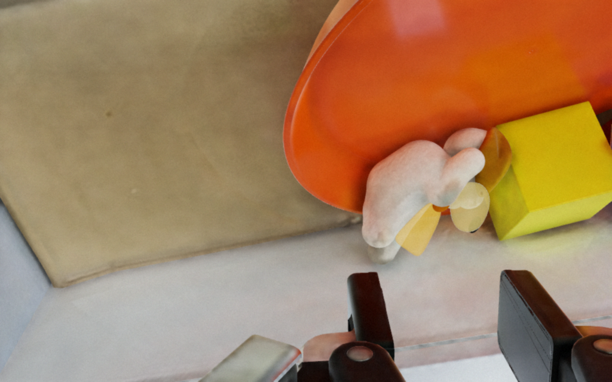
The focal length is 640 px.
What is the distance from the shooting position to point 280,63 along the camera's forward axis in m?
0.259

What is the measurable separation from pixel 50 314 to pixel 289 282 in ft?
0.362

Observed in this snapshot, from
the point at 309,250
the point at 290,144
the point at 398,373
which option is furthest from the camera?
the point at 309,250

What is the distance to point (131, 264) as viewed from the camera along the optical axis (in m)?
0.311

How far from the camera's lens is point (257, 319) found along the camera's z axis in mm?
258

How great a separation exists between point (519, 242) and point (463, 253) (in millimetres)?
24

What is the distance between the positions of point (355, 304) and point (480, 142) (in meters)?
0.127

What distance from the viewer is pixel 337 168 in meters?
0.258

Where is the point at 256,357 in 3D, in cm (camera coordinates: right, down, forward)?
(-0.9, 2.9, 11.3)

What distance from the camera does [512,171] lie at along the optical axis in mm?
258

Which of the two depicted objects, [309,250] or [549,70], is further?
[309,250]

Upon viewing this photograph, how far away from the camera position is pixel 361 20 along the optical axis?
7.57 inches

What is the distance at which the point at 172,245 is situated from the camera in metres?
0.307

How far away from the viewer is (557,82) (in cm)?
24.9

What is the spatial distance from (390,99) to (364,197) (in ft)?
0.173

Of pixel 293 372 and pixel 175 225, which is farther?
pixel 175 225

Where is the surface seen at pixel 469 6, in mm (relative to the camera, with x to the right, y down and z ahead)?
(50, -57, 197)
